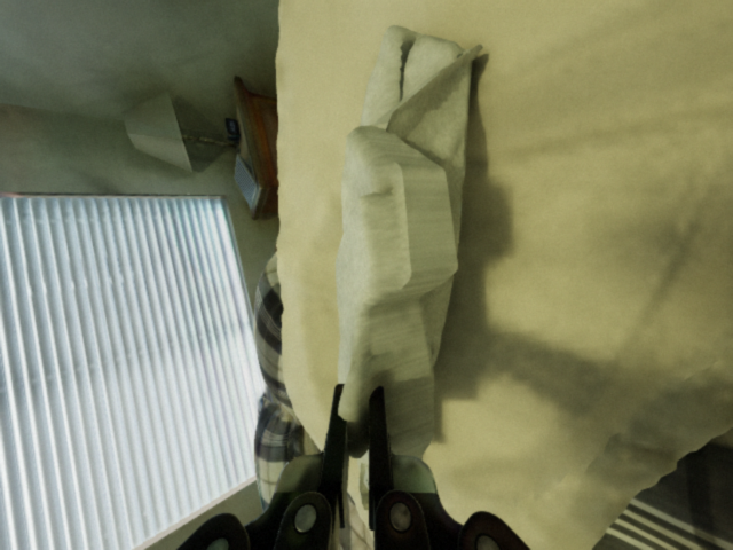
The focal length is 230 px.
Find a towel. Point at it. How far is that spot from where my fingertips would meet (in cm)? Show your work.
Where the fingertips would meet: pixel (359, 402), depth ≈ 10.0 cm
Towel: pixel (406, 147), depth ≈ 10.3 cm
Forward = object depth − fingertip depth = 10.3 − 10.0 = 0.3 cm
Right of the fingertips ≈ 2.1 cm
Down from the fingertips ≈ -11.3 cm
Distance = √(forward² + right² + down²) = √(0.3² + 2.1² + (-11.3)²) = 11.5 cm
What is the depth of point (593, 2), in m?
0.099
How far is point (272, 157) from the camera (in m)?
1.295
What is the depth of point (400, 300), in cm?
9.9
